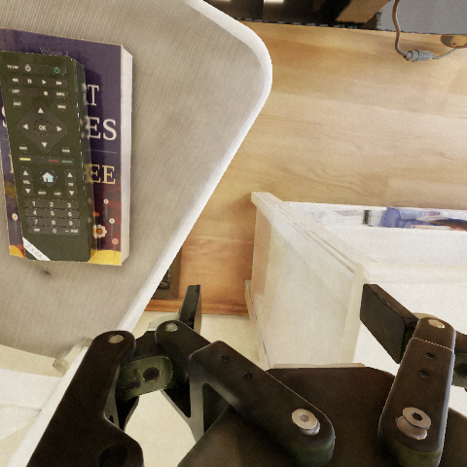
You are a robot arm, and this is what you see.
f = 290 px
(1) What's the depth of the black remote control in this frame? Tell me briefly.
Solution: Looks like 23.1 cm.
(2) Give me a length estimate for the black remote control. Tell me briefly.
Solution: Approximately 16.0 cm.
